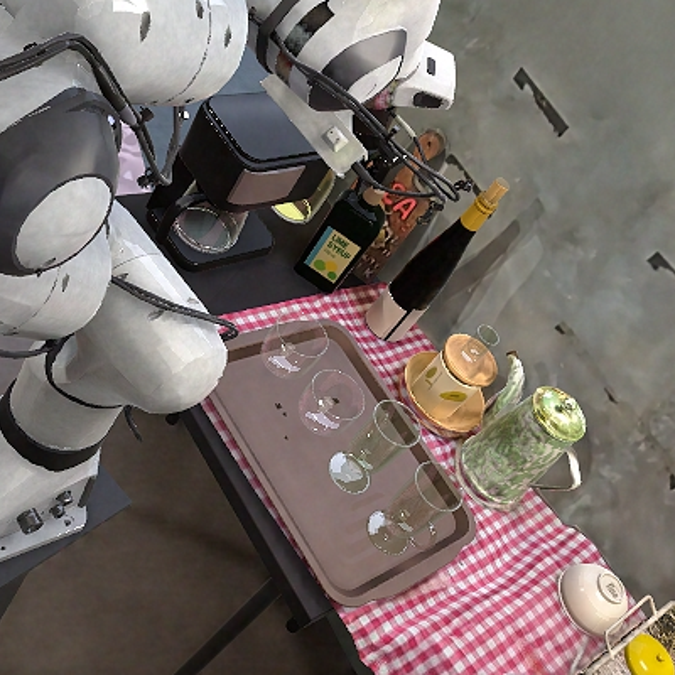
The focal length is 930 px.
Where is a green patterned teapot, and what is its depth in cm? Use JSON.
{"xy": [510, 466], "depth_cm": 140.1}
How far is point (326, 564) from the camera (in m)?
1.231
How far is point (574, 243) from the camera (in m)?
1.390
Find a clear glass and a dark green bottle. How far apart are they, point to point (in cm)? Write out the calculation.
Clear glass: at (334, 397), depth ≈ 138.8 cm
Dark green bottle: at (323, 264), depth ≈ 152.2 cm
Difference across the image ≈ 21.1 cm
Depth difference = 152.2 - 138.8 = 13.4 cm
Distance = √(difference across the image² + depth difference²) = √(21.1² + 13.4²) = 25.0 cm
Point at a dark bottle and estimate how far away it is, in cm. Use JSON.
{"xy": [410, 301], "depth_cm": 149.1}
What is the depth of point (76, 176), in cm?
52.1
